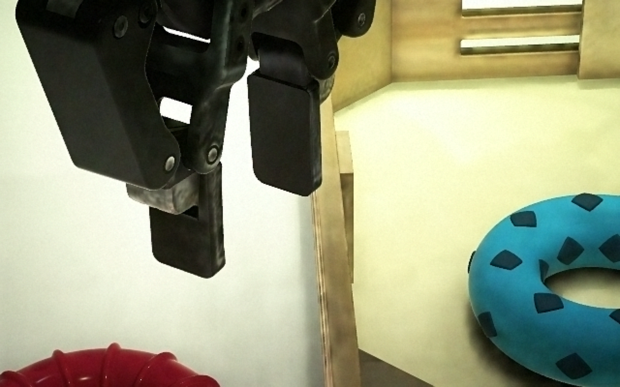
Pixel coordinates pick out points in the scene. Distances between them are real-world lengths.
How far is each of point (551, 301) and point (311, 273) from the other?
10.9 centimetres

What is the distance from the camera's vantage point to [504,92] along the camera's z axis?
70.6cm

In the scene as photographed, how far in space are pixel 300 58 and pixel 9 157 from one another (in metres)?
0.26

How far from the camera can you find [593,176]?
0.65 meters

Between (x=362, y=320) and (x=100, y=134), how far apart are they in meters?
0.21

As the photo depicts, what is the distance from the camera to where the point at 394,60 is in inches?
27.96

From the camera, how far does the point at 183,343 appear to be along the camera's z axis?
564 millimetres

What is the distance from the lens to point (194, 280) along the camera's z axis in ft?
1.96

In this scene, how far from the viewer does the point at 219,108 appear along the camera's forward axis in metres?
0.41

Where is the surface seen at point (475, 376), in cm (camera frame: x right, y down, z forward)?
(5.8, 6.5, 54.0)

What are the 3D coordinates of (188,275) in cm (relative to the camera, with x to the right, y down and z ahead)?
(-4.7, 3.2, 59.9)

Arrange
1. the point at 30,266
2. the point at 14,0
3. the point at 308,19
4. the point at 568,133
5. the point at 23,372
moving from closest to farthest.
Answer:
1. the point at 308,19
2. the point at 23,372
3. the point at 30,266
4. the point at 568,133
5. the point at 14,0

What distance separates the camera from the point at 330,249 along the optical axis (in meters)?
0.52

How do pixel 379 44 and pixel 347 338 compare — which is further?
pixel 379 44

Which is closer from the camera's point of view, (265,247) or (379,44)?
(265,247)

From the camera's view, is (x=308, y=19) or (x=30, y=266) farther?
(x=30, y=266)

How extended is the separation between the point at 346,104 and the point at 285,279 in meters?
0.13

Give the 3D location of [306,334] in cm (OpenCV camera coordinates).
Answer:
(-0.1, 5.2, 56.6)

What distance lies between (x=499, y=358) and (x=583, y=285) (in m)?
0.06

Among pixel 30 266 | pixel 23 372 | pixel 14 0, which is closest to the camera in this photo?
pixel 23 372

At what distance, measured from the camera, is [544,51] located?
71.2 centimetres

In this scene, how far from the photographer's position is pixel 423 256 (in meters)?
0.60

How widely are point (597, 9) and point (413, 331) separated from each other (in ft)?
0.69
